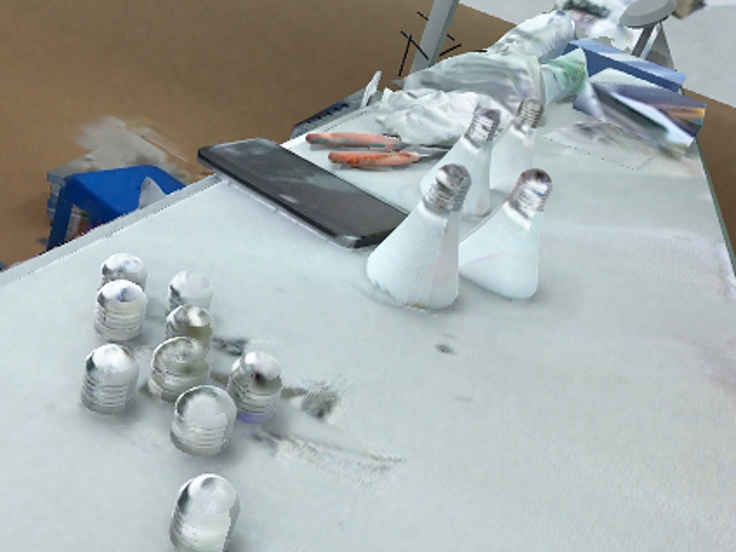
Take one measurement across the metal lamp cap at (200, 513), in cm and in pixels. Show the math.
Actual span ≈ 2.5 cm
Edge pixels: (174, 506), (235, 523)
Span in the image = sqrt((235 - 174)^2 + (523 - 506)^2) = 63 px
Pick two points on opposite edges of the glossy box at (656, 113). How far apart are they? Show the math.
Actual span ≈ 20.9 cm
Edge pixels: (583, 84), (697, 130)
Span in the image = sqrt((697 - 583)^2 + (130 - 84)^2) = 123 px
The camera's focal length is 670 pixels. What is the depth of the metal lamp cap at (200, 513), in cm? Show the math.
Distance = focal length * actual span / span in the image = 670 * 2.5 / 63 = 26.6 cm
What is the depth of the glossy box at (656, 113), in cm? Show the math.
Distance = focal length * actual span / span in the image = 670 * 20.9 / 123 = 113.8 cm
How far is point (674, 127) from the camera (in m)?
1.176
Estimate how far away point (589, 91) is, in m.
1.226
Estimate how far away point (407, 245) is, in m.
0.475
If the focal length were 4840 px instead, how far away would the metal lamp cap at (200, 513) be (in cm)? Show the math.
Distance = focal length * actual span / span in the image = 4840 * 2.5 / 63 = 192.1 cm
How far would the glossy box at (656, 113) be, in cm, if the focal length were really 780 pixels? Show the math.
Distance = focal length * actual span / span in the image = 780 * 20.9 / 123 = 132.5 cm
